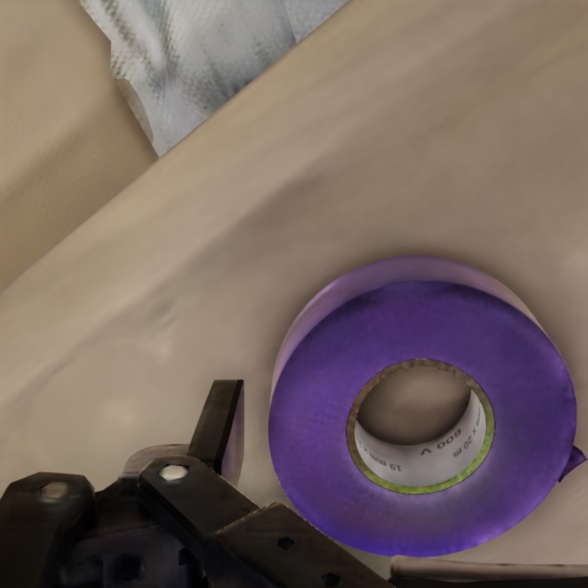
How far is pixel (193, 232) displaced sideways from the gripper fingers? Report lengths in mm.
Roughly 56 mm to the left.

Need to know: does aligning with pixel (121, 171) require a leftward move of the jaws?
Yes

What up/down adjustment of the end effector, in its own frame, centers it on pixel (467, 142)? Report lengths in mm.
You'd move 63 mm up.

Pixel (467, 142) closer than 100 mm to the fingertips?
Yes

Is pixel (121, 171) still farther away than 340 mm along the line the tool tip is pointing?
No

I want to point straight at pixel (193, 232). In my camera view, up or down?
That's a move up.

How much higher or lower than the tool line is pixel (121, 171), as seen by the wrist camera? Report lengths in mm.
Go 36 mm up.

